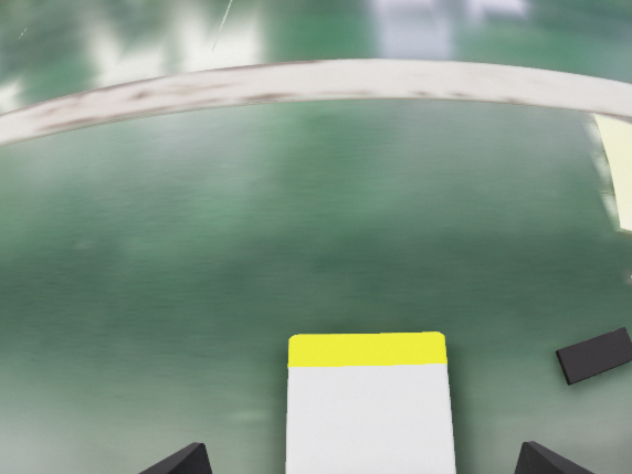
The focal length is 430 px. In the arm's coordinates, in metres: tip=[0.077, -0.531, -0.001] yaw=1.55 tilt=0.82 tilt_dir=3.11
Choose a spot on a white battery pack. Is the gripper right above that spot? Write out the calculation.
White battery pack: pixel (380, 420)
Spot straight below the gripper: (361, 473)
Offset right in the image ≈ 0.006 m
Offset up in the image ≈ 0.018 m
Image right, in the arm's axes = (cos(yaw), sin(yaw)) = (cos(1.55), sin(1.55)) = (0.021, 1.000)
Image up, in the arm's axes = (-sin(yaw), cos(yaw)) = (-1.000, 0.021)
Move = offset right × image right + offset up × image up = 0.006 × (0.021, 1.000) + 0.018 × (-1.000, 0.021) = (-0.018, 0.006) m
Target = tip + move = (0.077, -0.531) + (-0.018, 0.006) = (0.059, -0.525) m
Length of the move = √((-0.018)² + 0.006²) = 0.019 m
Lined up (within 0.02 m)? 0.019 < 0.02, so yes
